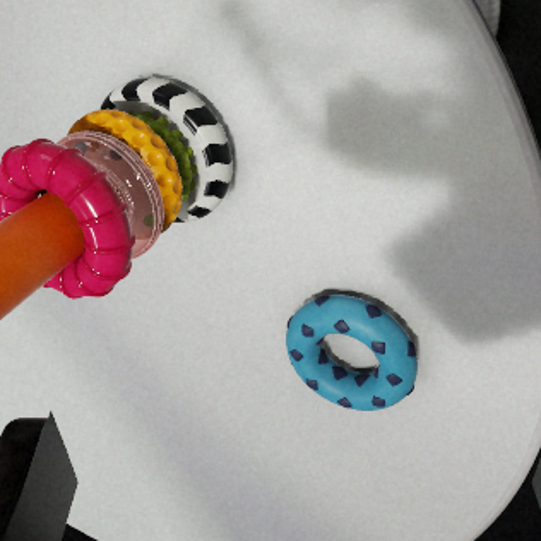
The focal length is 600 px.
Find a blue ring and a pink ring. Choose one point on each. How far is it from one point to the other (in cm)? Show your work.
Blue ring: at (355, 317), depth ≈ 39.7 cm
Pink ring: at (110, 230), depth ≈ 31.0 cm
Offset in the image plane ≈ 15.1 cm
Depth offset = 39.7 - 31.0 = 8.7 cm
Distance = √(offset in the image plane² + depth offset²) = √(15.1² + 8.7²) = 17.4 cm
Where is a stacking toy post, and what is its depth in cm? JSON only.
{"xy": [28, 262], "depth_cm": 29.1}
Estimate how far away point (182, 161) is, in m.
0.38
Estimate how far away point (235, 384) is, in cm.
52.2
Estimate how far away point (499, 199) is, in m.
0.34
